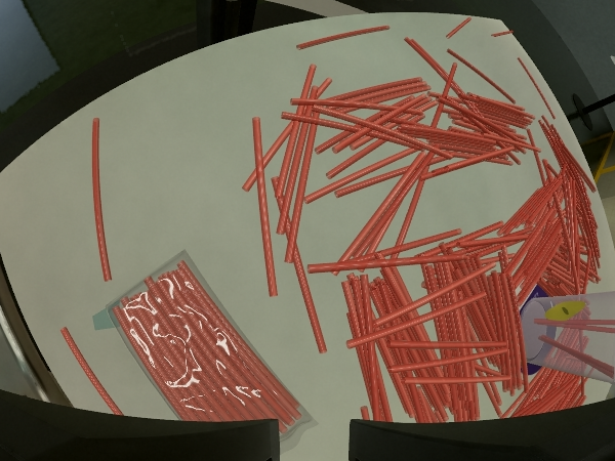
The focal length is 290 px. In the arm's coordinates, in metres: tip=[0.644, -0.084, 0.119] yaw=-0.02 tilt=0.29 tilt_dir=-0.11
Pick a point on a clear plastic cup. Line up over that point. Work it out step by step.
Clear plastic cup: pixel (585, 344)
Going straight down, the gripper lands at: (266, 356)
Error right in the image ≈ 0.255 m
Error up in the image ≈ -0.009 m, ignoring height (the point only appears above the landing spot because of the viewpoint)
Image right, in the arm's axes = (cos(yaw), sin(yaw)) = (cos(-0.02), sin(-0.02)) = (1.000, -0.020)
Image up, in the arm's axes = (-sin(yaw), cos(yaw)) = (0.020, 1.000)
Move = error right × image right + error up × image up = 0.255 × (1.000, -0.020) + (-0.009) × (0.020, 1.000) = (0.255, -0.014) m
Target = tip + move = (0.644, -0.084) + (0.255, -0.014) = (0.899, -0.098) m
Distance to move = √(0.255² + (-0.014)²) = 0.255 m
Lined up already (within 0.02 m)? 0.255 ≥ 0.02, so no
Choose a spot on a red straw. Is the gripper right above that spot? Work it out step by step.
Red straw: pixel (505, 294)
Going straight down, the gripper lands at: (266, 356)
Error right in the image ≈ 0.189 m
Error up in the image ≈ 0.039 m
Image right, in the arm's axes = (cos(yaw), sin(yaw)) = (cos(-0.02), sin(-0.02)) = (1.000, -0.020)
Image up, in the arm's axes = (-sin(yaw), cos(yaw)) = (0.020, 1.000)
Move = error right × image right + error up × image up = 0.189 × (1.000, -0.020) + 0.039 × (0.020, 1.000) = (0.190, 0.035) m
Target = tip + move = (0.644, -0.084) + (0.190, 0.035) = (0.834, -0.049) m
Distance to move = √(0.190² + 0.035²) = 0.193 m
Lined up (within 0.02 m)? 0.193 ≥ 0.02, so no
